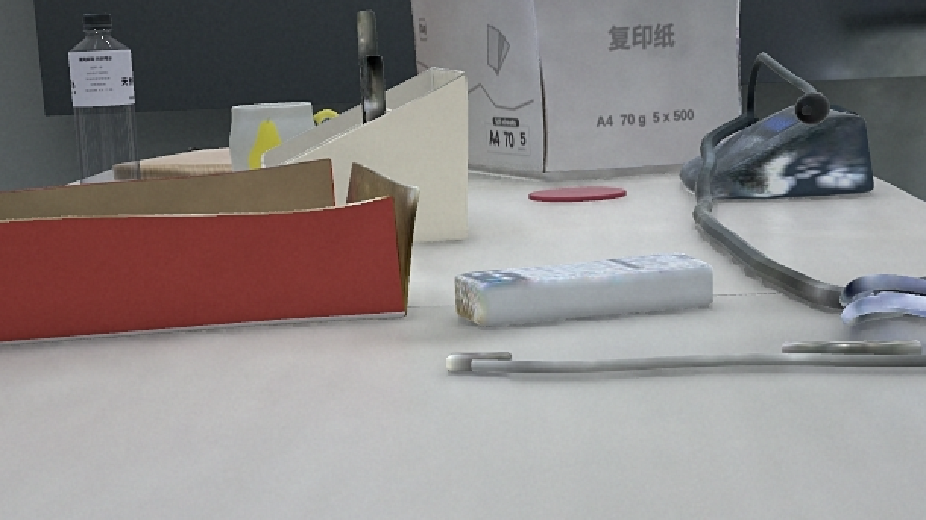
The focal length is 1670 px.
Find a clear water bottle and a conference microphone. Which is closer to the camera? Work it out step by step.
Clear water bottle: at (113, 109), depth ≈ 176.4 cm
Conference microphone: at (761, 166), depth ≈ 144.9 cm
Compare the depths: 144.9 < 176.4
Closer to the camera: conference microphone
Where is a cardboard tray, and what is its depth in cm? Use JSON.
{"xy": [336, 261], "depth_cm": 94.1}
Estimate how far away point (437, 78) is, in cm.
142.1
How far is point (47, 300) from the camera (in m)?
0.911
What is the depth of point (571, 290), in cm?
90.6
